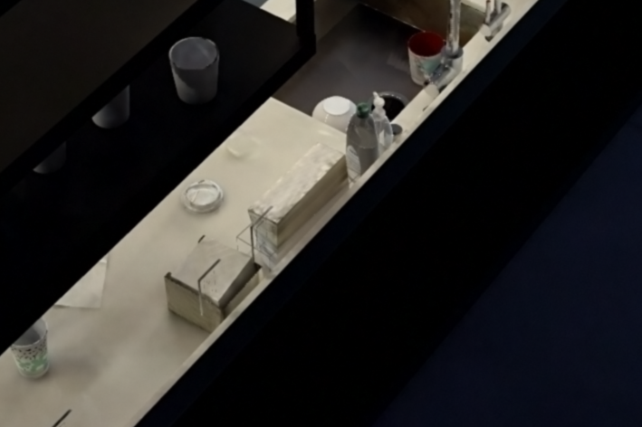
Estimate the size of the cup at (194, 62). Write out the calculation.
Real size ≈ 12.3 cm
Edge pixels: (194, 37), (194, 104)
Size in the image = 104 - 37 = 67 px
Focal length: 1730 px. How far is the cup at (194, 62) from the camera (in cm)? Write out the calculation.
Depth = focal length · real size / size in the image = 1730 · 12.3 / 67 = 317.6 cm
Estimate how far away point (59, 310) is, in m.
3.687
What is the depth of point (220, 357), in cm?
354.1
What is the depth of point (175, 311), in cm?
366.1
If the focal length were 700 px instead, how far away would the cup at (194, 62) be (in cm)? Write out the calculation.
Depth = focal length · real size / size in the image = 700 · 12.3 / 67 = 128.5 cm
